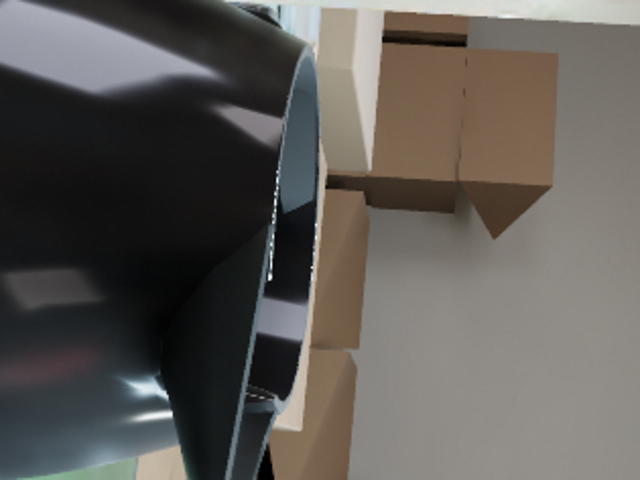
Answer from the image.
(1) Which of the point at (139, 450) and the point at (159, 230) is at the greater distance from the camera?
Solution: the point at (139, 450)
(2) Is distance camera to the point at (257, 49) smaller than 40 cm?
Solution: yes
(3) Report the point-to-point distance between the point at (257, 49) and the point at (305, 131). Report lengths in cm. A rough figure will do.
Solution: roughly 5 cm
